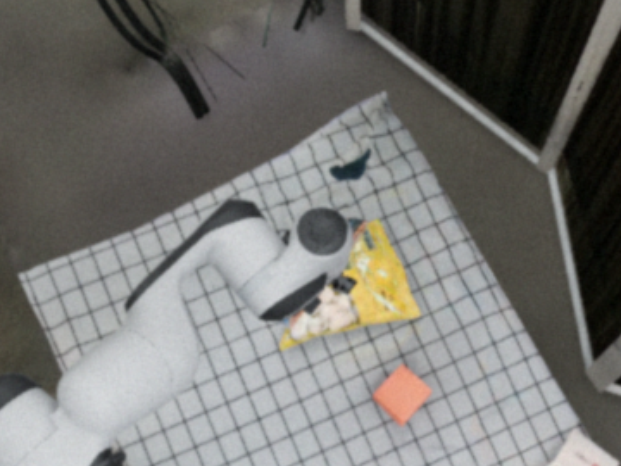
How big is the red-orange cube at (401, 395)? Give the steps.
Real span ~ 7.6 cm
Edge pixels: (386, 412), (417, 378)
Span in pixels = sqrt((417 - 386)**2 + (412 - 378)**2) = 46 px
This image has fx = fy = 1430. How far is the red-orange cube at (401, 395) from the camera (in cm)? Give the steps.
Distance from the camera = focal length * real span / span in pixels = 1430 * 7.6 / 46 = 236.3 cm
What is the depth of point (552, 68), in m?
2.697
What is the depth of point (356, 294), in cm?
243.0
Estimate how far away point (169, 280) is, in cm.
183.1
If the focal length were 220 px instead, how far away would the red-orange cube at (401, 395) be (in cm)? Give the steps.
Distance from the camera = focal length * real span / span in pixels = 220 * 7.6 / 46 = 36.3 cm
